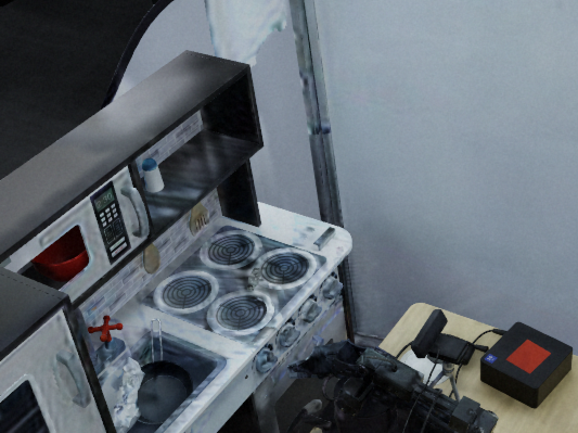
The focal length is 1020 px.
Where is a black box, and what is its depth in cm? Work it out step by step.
Pixel: (522, 363)
Opposite edges: (492, 346), (560, 381)
Apparent size = √((560 − 492)² + (381 − 346)²) = 76 px
Physical size ≈ 12.4 cm
Depth = focal length × physical size ÷ apparent size = 1020 × 12.4 ÷ 76 = 166.4 cm
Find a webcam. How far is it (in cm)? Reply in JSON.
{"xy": [446, 345], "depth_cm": 158.6}
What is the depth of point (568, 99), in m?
2.001
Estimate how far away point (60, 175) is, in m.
1.541
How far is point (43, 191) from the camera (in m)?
1.509
